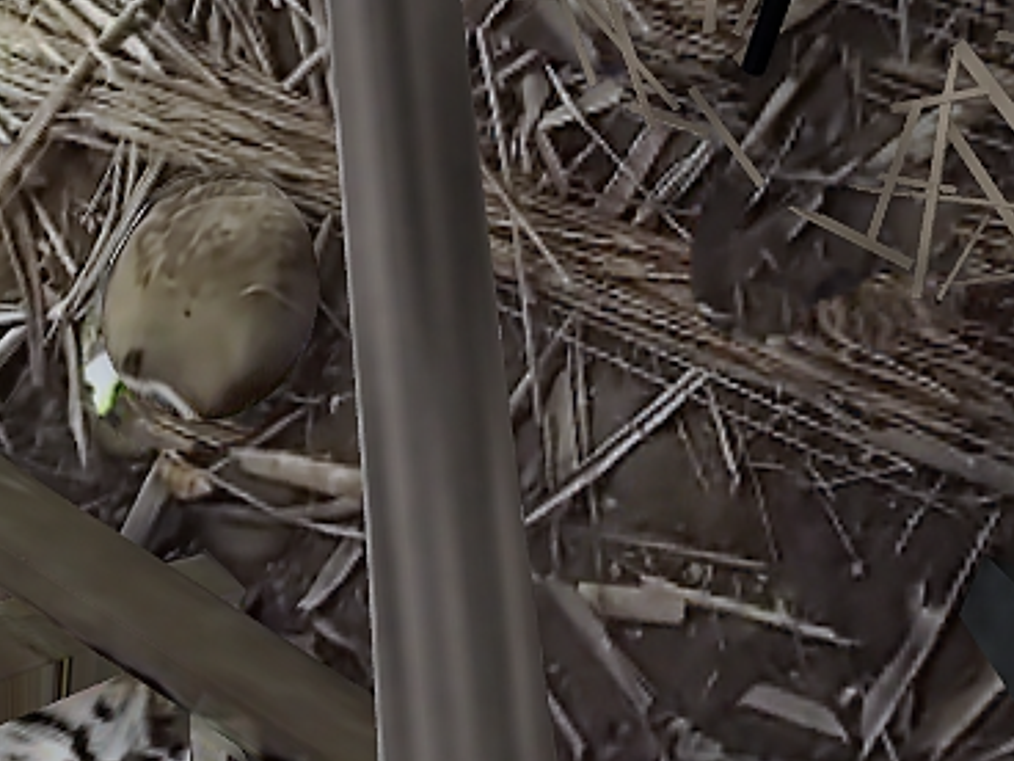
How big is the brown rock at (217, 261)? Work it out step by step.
Real span: about 17.6 cm
Edge pixels: (186, 418), (235, 171)
Span in the image = sqrt((235 - 186)^2 + (418 - 171)^2) = 252 px
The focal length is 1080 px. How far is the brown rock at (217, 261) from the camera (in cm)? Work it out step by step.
Distance = focal length * real span / span in the image = 1080 * 17.6 / 252 = 75.4 cm
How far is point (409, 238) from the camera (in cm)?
8.2
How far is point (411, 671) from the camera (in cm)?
8.0
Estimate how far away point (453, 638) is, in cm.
8.1
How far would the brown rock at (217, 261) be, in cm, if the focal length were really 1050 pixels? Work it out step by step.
Distance = focal length * real span / span in the image = 1050 * 17.6 / 252 = 73.3 cm
